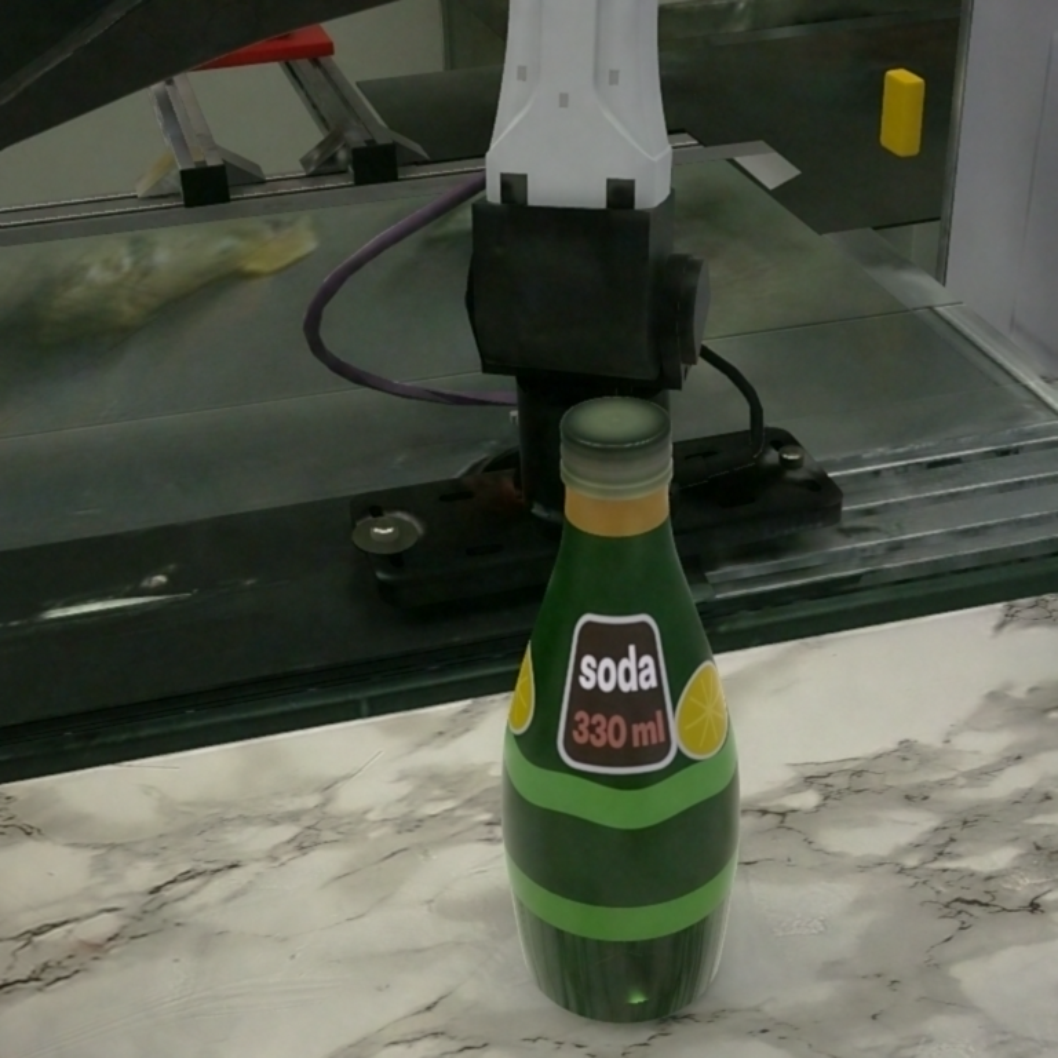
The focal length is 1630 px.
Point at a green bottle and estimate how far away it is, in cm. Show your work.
Position in the image: (621, 678)
Edge pixels: (503, 754), (737, 754)
Apparent size = 737 - 503 = 234 px
Actual size: about 6.4 cm
Depth = focal length * actual size / apparent size = 1630 * 6.4 / 234 = 44.6 cm
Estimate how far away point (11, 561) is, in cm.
71.1
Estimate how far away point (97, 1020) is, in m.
0.490
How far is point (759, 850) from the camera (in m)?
0.542
